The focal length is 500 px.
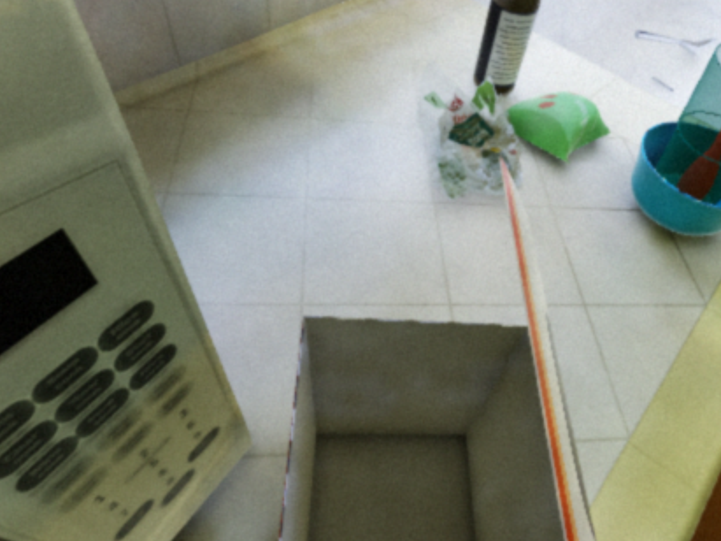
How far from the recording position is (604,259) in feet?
1.328

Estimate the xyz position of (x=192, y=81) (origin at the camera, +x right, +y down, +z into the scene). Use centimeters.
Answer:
(-15.5, -17.7, 52.5)

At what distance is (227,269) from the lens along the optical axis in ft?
1.253

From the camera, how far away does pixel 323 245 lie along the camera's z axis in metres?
0.401

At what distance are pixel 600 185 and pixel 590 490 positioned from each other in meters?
0.297

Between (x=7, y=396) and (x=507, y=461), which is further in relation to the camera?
(x=507, y=461)

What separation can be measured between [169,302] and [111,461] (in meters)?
0.058

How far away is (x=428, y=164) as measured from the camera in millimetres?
470

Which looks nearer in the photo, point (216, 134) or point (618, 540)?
point (618, 540)

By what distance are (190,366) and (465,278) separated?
0.821 ft

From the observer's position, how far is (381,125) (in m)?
0.502

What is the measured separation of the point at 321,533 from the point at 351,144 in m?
0.335

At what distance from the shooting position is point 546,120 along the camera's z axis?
1.619ft

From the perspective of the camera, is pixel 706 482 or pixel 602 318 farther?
pixel 602 318

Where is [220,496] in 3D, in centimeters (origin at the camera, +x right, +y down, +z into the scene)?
(-7.6, 12.6, 28.0)

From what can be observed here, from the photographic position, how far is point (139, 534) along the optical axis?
211 mm

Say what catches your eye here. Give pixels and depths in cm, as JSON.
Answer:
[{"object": "crumpled clear plastic wrapper", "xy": [469, 146], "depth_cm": 45.4}, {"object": "soy sauce bottle", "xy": [518, 2], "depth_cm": 47.1}, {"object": "green snack packet", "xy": [558, 127], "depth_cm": 48.7}]

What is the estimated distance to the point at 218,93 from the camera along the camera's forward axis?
516 mm
